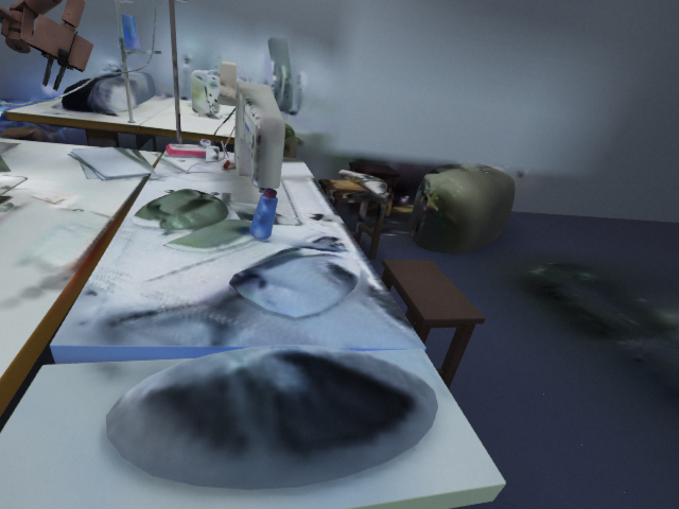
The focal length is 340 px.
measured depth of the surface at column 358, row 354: 0.451 meters
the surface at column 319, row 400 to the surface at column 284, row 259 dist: 0.342 meters
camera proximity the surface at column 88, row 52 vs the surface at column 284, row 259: the surface at column 284, row 259
